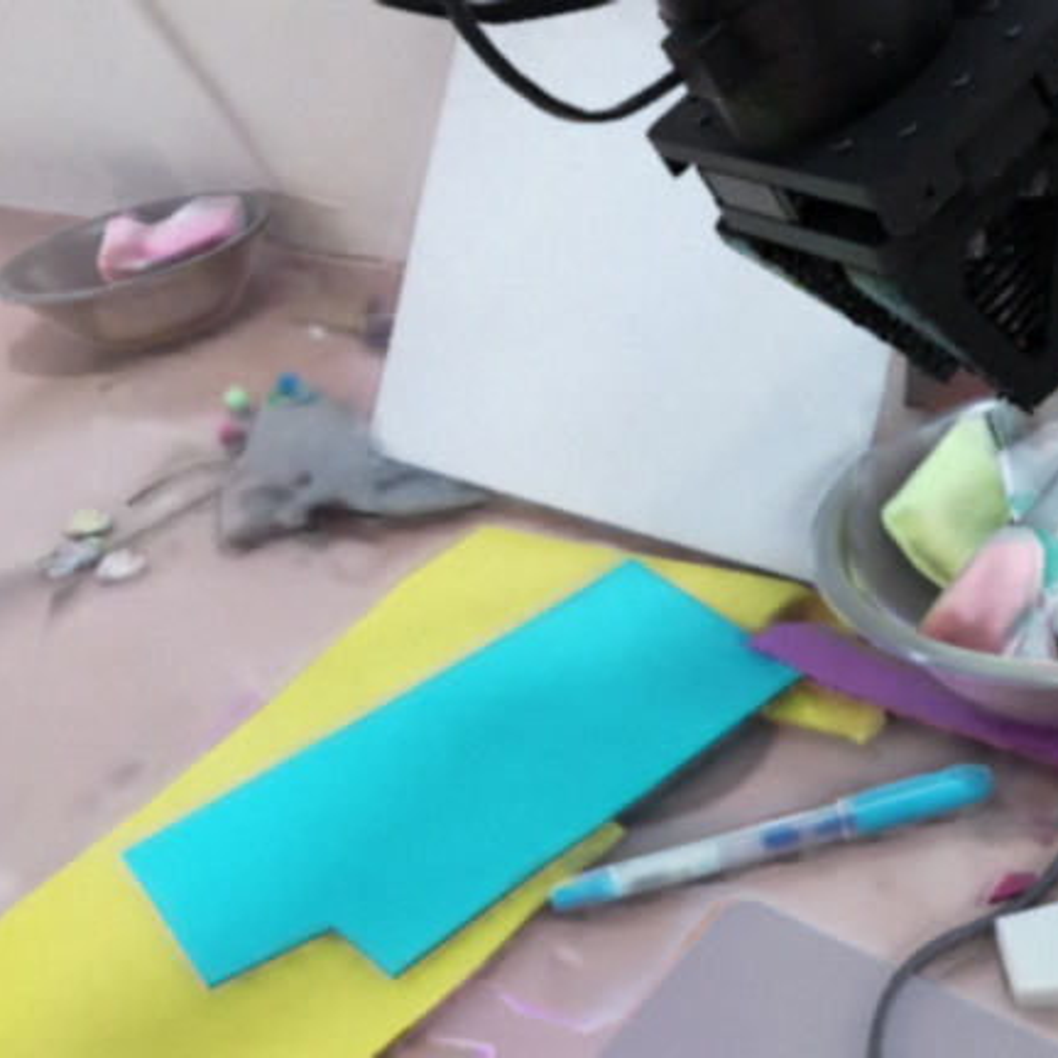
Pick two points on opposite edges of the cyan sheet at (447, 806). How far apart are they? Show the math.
Real size ≈ 19.6 cm
Opposite edges: (188, 956), (746, 634)
Apparent size = sqrt((746 - 188)^2 + (956 - 634)^2) = 644 px
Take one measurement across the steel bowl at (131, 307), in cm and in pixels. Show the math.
Real size ≈ 13.4 cm
Opposite edges: (20, 306), (257, 246)
Apparent size = sqrt((257 - 20)^2 + (306 - 246)^2) = 244 px
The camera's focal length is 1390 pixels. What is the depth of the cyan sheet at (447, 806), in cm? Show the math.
Depth = focal length * real size / apparent size = 1390 * 19.6 / 644 = 42.3 cm
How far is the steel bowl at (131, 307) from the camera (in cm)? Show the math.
Depth = focal length * real size / apparent size = 1390 * 13.4 / 244 = 76.3 cm
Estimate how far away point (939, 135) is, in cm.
28.2
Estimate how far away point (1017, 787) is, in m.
0.40
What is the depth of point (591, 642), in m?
0.49
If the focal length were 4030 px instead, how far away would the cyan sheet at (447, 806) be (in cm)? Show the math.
Depth = focal length * real size / apparent size = 4030 * 19.6 / 644 = 122.7 cm
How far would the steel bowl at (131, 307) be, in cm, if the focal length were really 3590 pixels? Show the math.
Depth = focal length * real size / apparent size = 3590 * 13.4 / 244 = 197.2 cm
